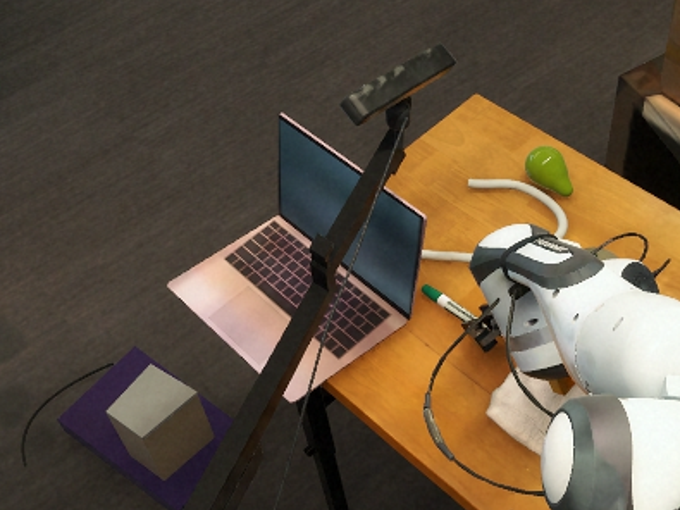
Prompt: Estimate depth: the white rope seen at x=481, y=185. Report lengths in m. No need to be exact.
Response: 1.6

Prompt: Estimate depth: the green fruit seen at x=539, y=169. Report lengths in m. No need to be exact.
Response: 1.6

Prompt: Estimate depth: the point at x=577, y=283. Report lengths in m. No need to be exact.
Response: 0.9

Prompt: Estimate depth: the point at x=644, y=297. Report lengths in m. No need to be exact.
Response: 0.8

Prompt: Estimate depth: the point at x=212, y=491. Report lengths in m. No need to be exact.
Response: 1.0

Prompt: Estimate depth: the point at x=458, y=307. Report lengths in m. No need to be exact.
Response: 1.5

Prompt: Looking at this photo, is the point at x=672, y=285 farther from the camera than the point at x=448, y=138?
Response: No.

